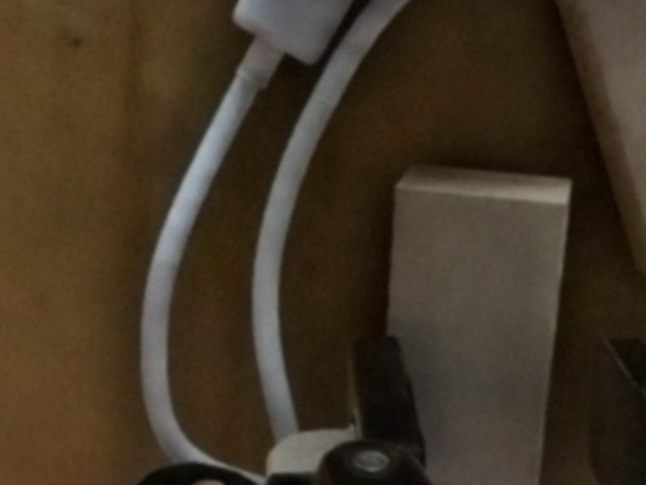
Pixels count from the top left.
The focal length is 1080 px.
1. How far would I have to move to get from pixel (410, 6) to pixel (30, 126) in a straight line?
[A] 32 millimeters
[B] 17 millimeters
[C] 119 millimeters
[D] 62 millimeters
D
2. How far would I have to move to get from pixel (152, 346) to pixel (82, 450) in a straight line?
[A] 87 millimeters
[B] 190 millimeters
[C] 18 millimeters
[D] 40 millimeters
D
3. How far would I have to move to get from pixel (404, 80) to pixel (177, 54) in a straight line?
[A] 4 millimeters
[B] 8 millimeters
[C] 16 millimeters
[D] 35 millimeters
D
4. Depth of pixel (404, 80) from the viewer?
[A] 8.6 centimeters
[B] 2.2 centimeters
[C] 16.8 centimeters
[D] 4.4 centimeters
C
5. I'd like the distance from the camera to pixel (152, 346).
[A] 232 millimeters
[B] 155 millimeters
B
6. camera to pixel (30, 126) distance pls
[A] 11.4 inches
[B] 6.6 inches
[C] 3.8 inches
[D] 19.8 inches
B
